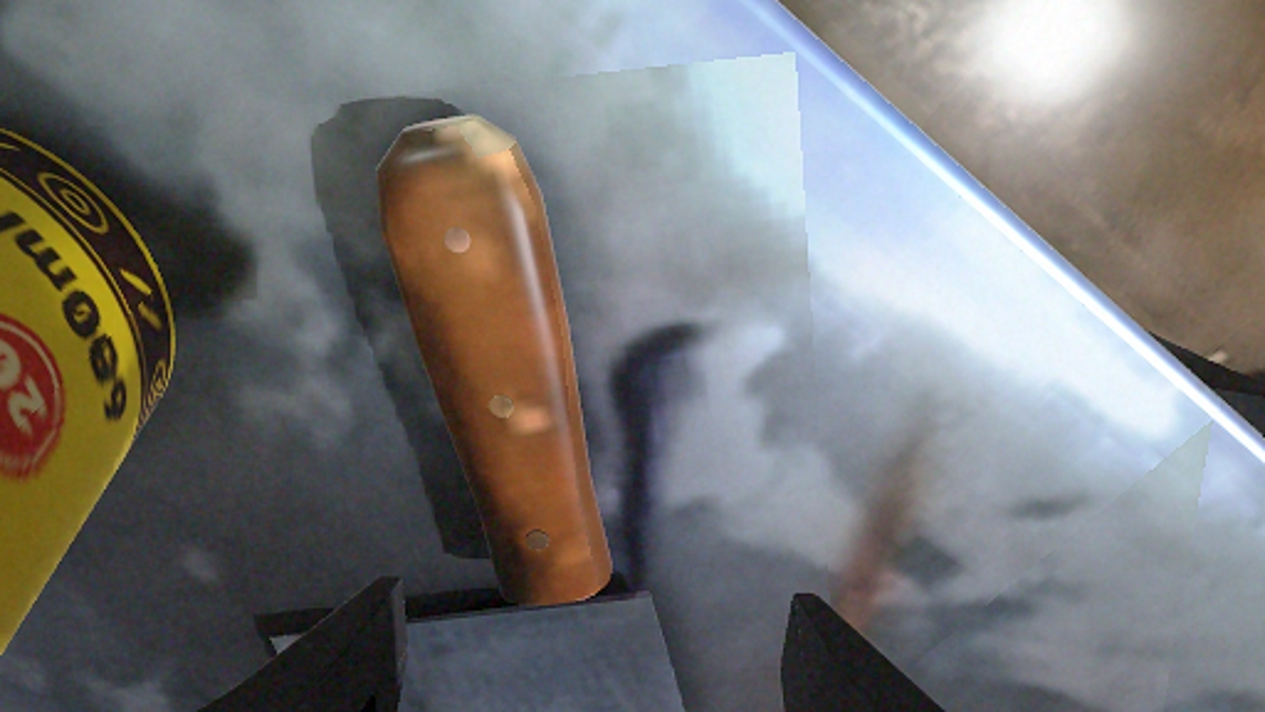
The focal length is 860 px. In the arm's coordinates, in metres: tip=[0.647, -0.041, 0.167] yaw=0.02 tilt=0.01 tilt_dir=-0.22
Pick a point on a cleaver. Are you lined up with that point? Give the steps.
Cleaver: at (586, 656)
Spot straight below the gripper: (604, 330)
Offset right in the image ~ -0.001 m
Offset up in the image ~ -0.093 m
Image right, in the arm's axes = (cos(yaw), sin(yaw)) = (cos(0.02), sin(0.02)) = (1.000, 0.020)
Image up, in the arm's axes = (-sin(yaw), cos(yaw)) = (-0.020, 1.000)
Move = offset right * image right + offset up * image up = -0.001 * (1.000, 0.020) + (-0.093) * (-0.020, 1.000) = (0.001, -0.093) m
Target = tip + move = (0.647, -0.041) + (0.001, -0.093) = (0.648, -0.134) m
Length of the move = sqrt(0.001**2 + (-0.093)**2) = 0.093 m
Lined up (within 0.02 m)? 0.093 >= 0.02, so no
